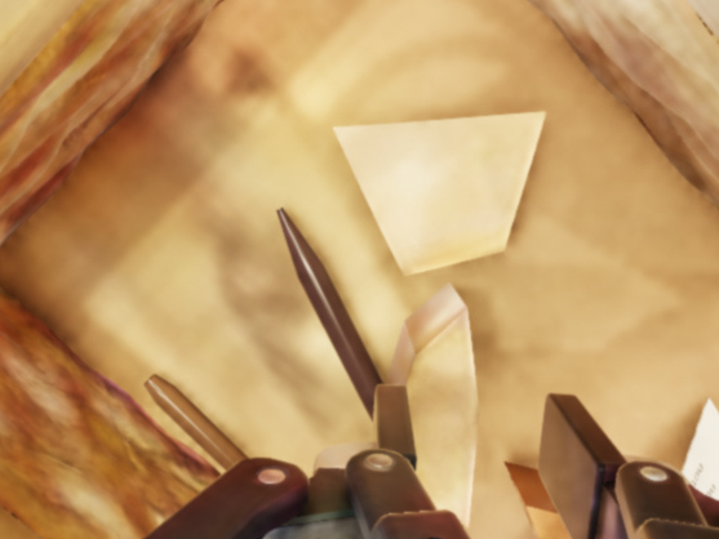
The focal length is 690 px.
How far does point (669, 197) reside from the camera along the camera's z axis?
0.677 feet

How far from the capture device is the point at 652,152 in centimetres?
20.4

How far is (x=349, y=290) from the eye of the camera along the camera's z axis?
8.27 inches

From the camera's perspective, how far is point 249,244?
0.21 m

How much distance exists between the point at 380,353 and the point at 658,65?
4.41 inches

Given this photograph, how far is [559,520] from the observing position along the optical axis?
197 millimetres

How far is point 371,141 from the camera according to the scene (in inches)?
7.02

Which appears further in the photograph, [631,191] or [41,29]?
[631,191]

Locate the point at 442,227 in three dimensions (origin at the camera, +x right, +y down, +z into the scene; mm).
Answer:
(22, -11, 183)

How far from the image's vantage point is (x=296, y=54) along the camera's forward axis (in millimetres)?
196

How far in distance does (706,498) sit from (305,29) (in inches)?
5.99

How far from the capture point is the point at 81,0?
0.422 ft

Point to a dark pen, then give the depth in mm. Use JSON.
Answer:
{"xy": [344, 338], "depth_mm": 204}

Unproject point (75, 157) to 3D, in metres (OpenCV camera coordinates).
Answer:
(-0.079, -0.031, 0.196)

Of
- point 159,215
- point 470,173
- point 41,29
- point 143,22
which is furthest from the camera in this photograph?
point 159,215

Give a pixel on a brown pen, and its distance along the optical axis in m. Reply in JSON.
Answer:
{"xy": [200, 423], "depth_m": 0.210}

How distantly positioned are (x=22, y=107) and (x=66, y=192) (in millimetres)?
63

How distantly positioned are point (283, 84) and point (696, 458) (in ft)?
0.55

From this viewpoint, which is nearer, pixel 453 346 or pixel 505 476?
pixel 453 346
